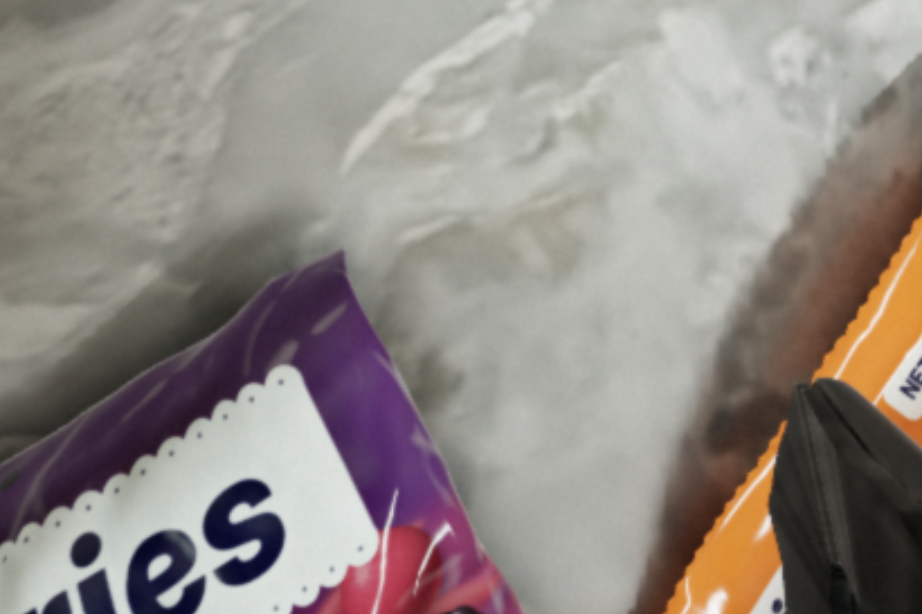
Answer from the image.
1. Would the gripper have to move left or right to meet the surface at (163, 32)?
Left
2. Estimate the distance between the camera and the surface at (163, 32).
216 mm
